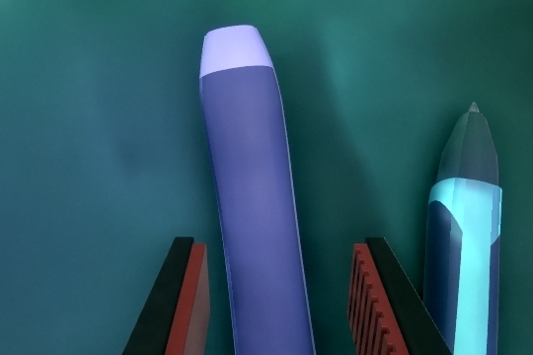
1. what in-plane offset gets the end effector aligned with point (218, 85) in the wrist cam view
Reply in plain English.
In its own frame, the gripper should go toward point (218, 85) by 1.6 cm to the left and 4.1 cm up.
2. Relative to my gripper, is the light blue pen at (461, 257) on the left or the right? Reply in plain English.
With respect to the fingers, the light blue pen at (461, 257) is located on the right.
3. How big is the gap between the gripper tips and point (241, 224)? Reply in plain English.
Point (241, 224) sits 2.0 cm from the gripper's fingertips.
4. How far is point (215, 116) displaced sideways from the gripper fingers? Reply in plain English.
To line the gripper up with point (215, 116), it needs to move 1.7 cm to the left.
5. From this vantage point, how far off is the light blue pen at (461, 257)? Reply in plain English.
Measured from the camera, the light blue pen at (461, 257) is 12.3 cm away.
